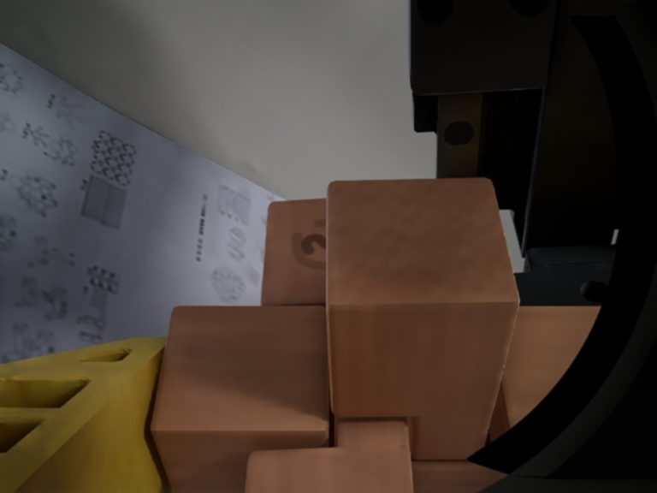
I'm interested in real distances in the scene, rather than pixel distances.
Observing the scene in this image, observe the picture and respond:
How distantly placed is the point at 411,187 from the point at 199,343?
0.033 meters

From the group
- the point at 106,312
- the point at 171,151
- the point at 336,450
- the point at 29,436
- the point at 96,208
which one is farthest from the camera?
the point at 171,151

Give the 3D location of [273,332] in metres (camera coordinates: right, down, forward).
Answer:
(-0.007, 0.011, 0.094)

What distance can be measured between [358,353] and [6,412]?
3.4 cm

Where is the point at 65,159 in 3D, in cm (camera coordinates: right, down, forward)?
(-10.7, -3.5, 30.1)

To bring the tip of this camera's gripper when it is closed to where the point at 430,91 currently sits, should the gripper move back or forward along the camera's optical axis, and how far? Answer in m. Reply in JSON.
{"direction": "forward", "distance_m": 0.026}

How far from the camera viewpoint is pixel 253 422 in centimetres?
8.5

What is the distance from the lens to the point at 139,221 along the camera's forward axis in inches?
12.20

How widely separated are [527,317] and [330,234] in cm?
3.3

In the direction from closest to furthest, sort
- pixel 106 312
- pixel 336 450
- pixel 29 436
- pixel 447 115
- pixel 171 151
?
pixel 29 436 < pixel 336 450 < pixel 447 115 < pixel 106 312 < pixel 171 151

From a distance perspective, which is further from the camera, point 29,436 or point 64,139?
point 64,139

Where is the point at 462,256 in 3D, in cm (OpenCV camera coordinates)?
(1.3, 0.1, 7.4)

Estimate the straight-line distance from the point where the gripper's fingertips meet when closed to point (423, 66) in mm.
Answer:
54

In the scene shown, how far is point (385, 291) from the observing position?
71 millimetres

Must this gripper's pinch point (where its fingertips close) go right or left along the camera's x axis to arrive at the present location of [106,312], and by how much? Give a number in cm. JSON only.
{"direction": "left", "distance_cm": 9.3}

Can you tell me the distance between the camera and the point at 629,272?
1.7cm

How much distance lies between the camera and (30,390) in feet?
0.268

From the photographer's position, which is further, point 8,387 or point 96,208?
point 96,208

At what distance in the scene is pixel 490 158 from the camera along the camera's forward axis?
16.0 cm

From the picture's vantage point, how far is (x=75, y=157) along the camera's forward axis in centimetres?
30.5

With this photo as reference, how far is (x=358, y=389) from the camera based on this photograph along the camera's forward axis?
0.080 m

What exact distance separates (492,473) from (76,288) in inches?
8.36

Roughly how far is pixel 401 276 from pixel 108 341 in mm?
217

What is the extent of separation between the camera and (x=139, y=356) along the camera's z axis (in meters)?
0.089

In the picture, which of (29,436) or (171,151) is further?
(171,151)

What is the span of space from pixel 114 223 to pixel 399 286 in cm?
24.8

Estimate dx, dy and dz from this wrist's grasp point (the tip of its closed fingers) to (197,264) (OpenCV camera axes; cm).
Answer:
(-6.7, -1.0, 21.4)
